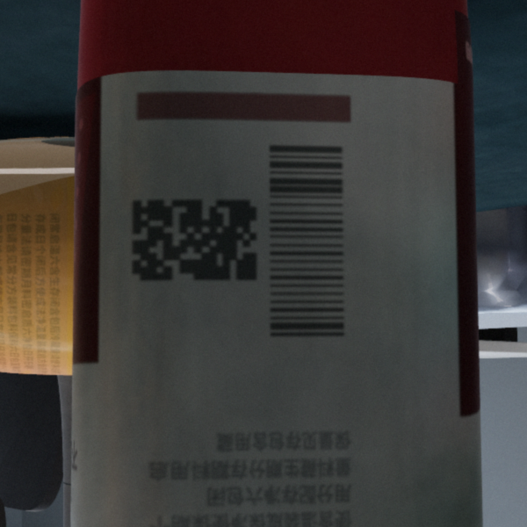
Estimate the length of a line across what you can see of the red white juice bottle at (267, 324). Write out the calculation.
Actual size ≈ 5.7 cm
Endpoints: (72, 324), (478, 324)
Apparent size = 478 − 72 = 406 px
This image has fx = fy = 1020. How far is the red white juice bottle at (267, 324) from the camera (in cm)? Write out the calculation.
Distance = focal length × actual size ÷ apparent size = 1020 × 5.7 ÷ 406 = 14.3 cm
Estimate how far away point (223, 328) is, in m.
0.137
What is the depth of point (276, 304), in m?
0.138
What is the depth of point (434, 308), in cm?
14.2
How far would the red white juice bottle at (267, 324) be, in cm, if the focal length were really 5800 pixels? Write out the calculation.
Distance = focal length × actual size ÷ apparent size = 5800 × 5.7 ÷ 406 = 81.4 cm
